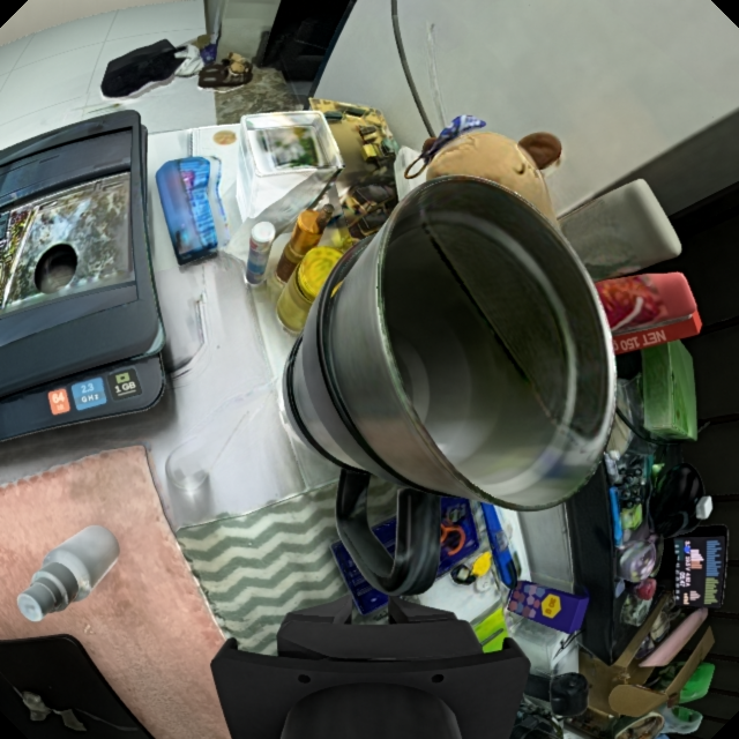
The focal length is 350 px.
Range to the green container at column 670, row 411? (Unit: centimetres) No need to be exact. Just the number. 20
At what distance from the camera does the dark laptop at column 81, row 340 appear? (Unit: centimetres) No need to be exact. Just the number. 16
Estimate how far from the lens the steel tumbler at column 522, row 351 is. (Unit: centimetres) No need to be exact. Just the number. 15
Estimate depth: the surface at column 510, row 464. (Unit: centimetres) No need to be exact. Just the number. 12
